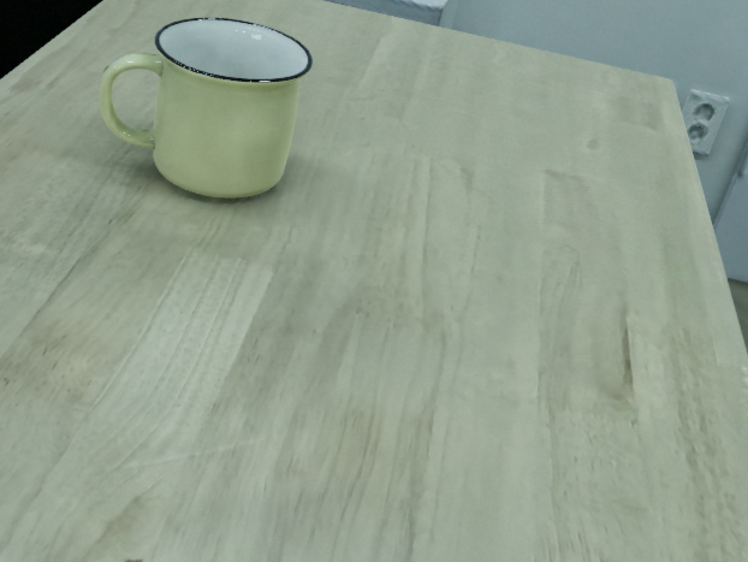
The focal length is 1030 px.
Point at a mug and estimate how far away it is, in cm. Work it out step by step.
Pixel: (199, 107)
Opposite edges: (101, 74), (294, 126)
Apparent size = √((294 - 101)² + (126 - 74)²) = 200 px
True size ≈ 12.0 cm
Distance from the camera = focal length · true size / apparent size = 1030 · 12.0 / 200 = 61.8 cm
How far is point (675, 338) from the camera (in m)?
0.586
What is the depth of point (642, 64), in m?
1.939
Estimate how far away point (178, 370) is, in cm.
49.4
